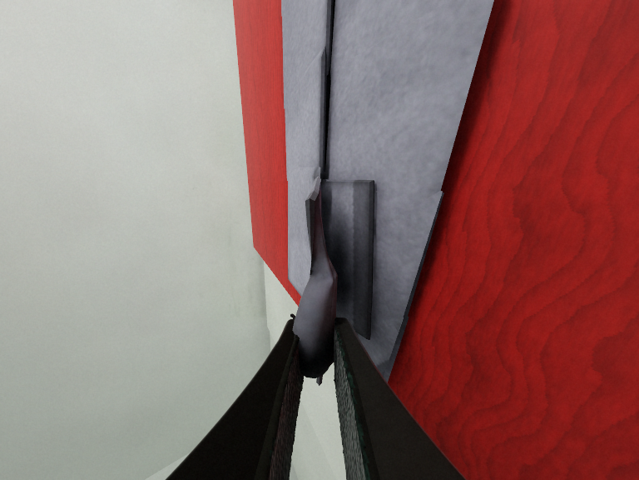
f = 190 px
Input: Distance of point (x=460, y=300) from the lens in centimeters?
Output: 8.7 centimetres
Input: Identify whichever of point (x=493, y=229) and point (x=388, y=165) lies farther from the camera.
Output: point (x=388, y=165)
Input: How far does point (x=157, y=353) lie from the point of view of this shot in centimeters?
Output: 63.2 centimetres
Input: Is the camera more than 20 centimetres away from point (x=492, y=220)? Return a boolean.
Output: false
Input: Who's farther from the camera here, point (x=175, y=197) or point (x=321, y=271)?
Output: point (x=175, y=197)
Input: What's the straight distance from point (x=460, y=300) over to point (x=388, y=165) in centimeters?
Output: 7.3 centimetres
Input: Point (x=493, y=229) to point (x=157, y=353), how far in centimeters?
Output: 90.4 centimetres
